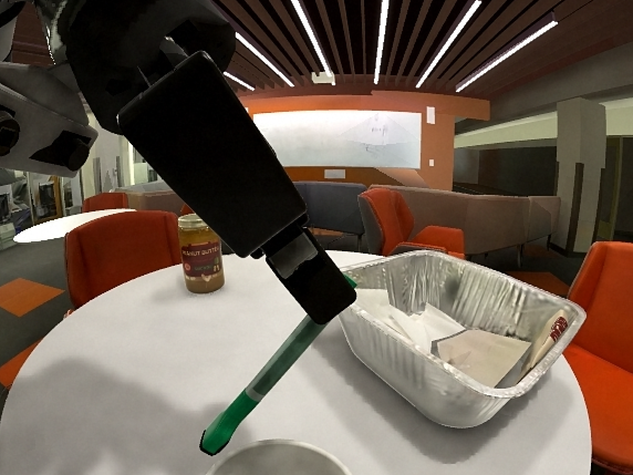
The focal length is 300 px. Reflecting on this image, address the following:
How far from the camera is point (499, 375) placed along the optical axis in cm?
26.7

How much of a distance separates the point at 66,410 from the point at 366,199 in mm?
1560

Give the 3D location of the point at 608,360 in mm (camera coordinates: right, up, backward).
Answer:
(1013, -419, -621)

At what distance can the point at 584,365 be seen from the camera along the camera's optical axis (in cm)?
60.9

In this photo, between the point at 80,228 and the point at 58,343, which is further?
the point at 80,228

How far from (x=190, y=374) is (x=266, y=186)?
14.14 inches

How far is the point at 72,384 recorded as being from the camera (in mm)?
280

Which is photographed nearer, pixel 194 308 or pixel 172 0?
pixel 172 0

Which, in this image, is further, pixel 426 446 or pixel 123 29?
pixel 426 446

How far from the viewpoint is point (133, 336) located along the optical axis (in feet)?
1.367

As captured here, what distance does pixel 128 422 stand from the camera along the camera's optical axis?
0.246 meters

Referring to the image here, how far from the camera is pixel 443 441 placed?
0.770 feet

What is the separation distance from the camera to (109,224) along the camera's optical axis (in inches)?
40.26

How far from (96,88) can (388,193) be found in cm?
196.6

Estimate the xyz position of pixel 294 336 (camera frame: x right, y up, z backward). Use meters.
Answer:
(-0.010, -0.044, -0.129)

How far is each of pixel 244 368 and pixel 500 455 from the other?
12.85 inches

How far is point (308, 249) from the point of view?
106mm
